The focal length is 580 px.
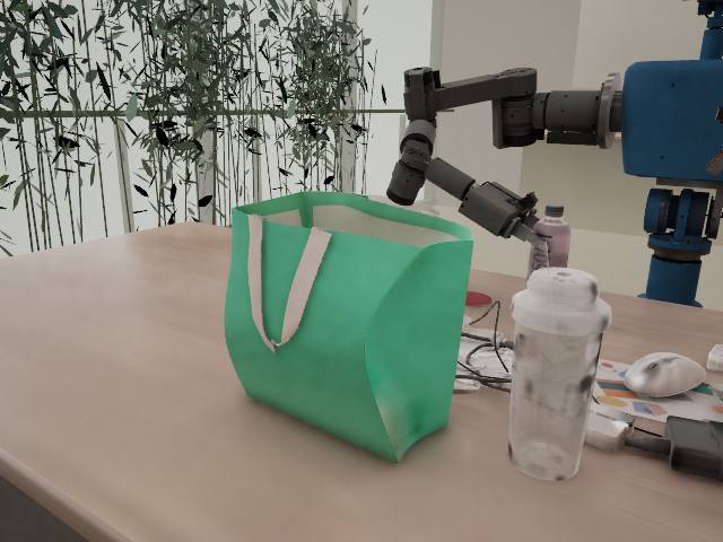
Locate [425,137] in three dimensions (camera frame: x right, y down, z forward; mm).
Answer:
(136, -284, 1224)

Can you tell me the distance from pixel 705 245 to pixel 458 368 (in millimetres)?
761

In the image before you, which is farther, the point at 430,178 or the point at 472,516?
the point at 430,178

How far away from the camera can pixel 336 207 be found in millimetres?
711

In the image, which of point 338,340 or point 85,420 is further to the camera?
point 85,420

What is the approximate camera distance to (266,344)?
0.638 metres

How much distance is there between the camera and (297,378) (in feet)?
2.044

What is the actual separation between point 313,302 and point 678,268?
1.004m

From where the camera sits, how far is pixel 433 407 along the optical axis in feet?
2.102

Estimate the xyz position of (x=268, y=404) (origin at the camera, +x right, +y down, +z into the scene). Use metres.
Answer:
(-0.117, 0.167, 0.720)

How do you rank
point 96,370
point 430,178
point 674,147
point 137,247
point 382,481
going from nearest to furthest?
point 382,481 < point 96,370 < point 430,178 < point 674,147 < point 137,247

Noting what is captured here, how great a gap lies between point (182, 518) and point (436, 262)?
0.331 metres

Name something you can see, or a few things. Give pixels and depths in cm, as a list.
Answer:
- whitish shaker bottle (543,440): 56.9 cm
- white computer mouse (677,374): 74.5 cm
- dark grey block (697,437): 61.6 cm
- green tote bag (315,351): 57.7 cm

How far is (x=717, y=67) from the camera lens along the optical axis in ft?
3.611

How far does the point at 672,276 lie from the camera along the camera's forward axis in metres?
1.261

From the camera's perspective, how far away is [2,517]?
159.9 cm

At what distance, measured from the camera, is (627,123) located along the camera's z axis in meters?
1.227

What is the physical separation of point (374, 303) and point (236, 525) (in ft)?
0.769
